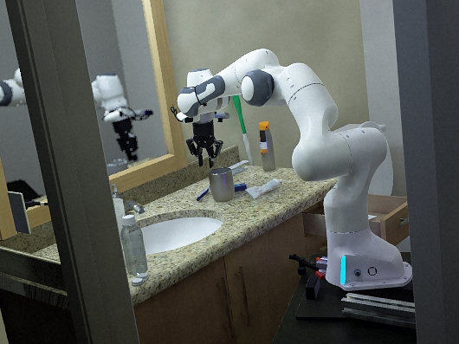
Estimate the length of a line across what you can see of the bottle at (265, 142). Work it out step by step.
Real size ≈ 20.0 cm
Opposite edges: (263, 121), (269, 171)
Size in pixels = √((269 − 263)² + (171 − 121)²) = 50 px
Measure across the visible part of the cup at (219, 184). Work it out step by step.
Real size ≈ 8.2 cm
Opposite edges: (210, 186), (233, 183)
Size in pixels = √((233 − 210)² + (186 − 183)²) = 23 px
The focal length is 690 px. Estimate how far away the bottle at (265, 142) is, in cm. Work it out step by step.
Distance = focal length × real size ÷ size in pixels = 690 × 20.0 ÷ 50 = 276.0 cm
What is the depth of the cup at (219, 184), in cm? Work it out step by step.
Distance = focal length × real size ÷ size in pixels = 690 × 8.2 ÷ 23 = 246.0 cm
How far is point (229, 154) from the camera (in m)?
2.860
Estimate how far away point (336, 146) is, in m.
1.682
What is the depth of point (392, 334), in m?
1.607
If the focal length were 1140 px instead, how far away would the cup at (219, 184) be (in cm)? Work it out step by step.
Distance = focal length × real size ÷ size in pixels = 1140 × 8.2 ÷ 23 = 406.4 cm
